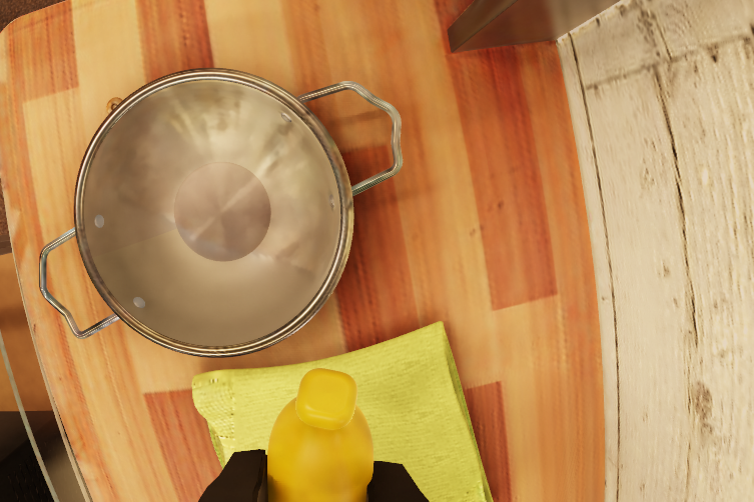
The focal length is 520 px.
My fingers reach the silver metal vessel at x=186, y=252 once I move 0.053 m left, 0.067 m up and 0.053 m forward.
